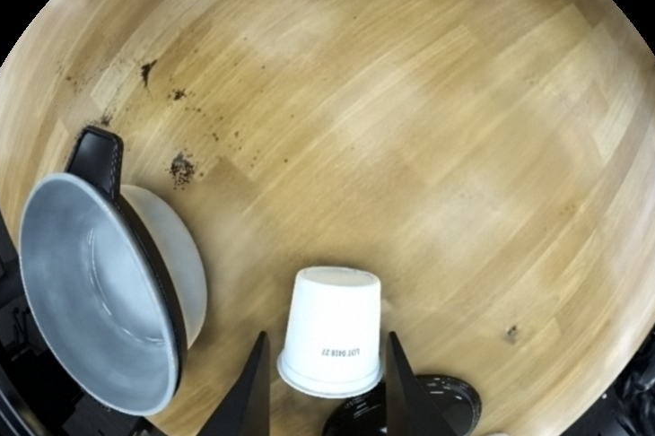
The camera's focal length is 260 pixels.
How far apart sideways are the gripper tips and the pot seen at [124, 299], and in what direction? left: 14 centimeters
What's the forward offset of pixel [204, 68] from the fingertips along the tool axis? 6 centimeters
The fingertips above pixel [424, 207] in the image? no
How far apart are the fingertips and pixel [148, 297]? 11 centimeters
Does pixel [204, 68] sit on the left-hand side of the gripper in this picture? yes
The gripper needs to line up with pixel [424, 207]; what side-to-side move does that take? right: 5 centimeters
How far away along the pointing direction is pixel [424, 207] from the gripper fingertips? 3 centimeters
